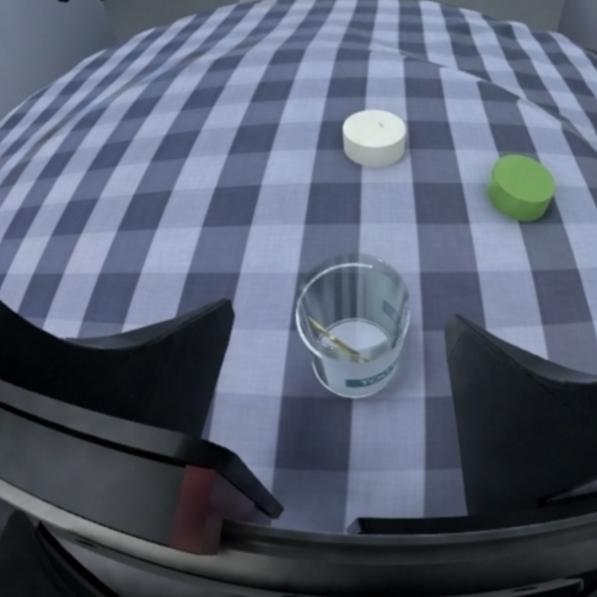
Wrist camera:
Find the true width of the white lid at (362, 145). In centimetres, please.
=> roughly 4.7 centimetres
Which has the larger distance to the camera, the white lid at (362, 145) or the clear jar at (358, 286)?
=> the white lid
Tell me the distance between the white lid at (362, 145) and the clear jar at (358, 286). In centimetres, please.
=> roughly 13.7 centimetres
